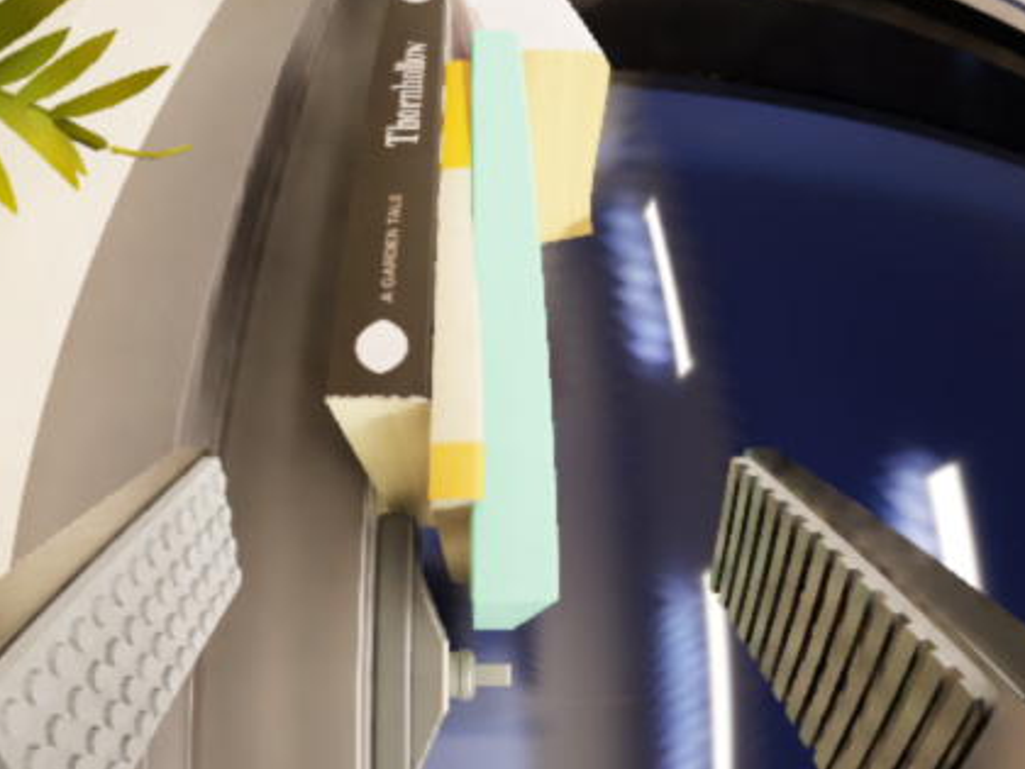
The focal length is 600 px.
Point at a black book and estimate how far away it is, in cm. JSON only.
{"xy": [401, 89], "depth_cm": 17.2}
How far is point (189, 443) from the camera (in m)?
0.17
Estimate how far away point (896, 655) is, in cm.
3.9
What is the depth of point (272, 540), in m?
0.17
